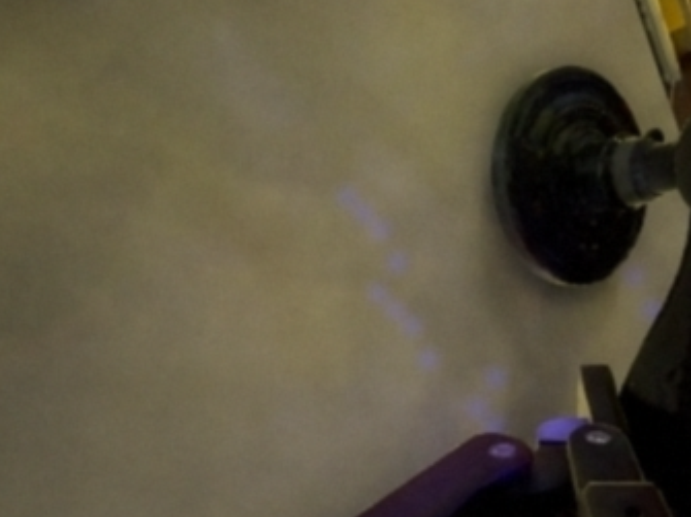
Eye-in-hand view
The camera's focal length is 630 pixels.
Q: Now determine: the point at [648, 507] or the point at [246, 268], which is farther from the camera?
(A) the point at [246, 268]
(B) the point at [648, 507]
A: A
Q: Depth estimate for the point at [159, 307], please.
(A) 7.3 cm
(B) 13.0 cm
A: B
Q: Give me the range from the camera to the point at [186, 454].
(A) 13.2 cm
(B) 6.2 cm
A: A
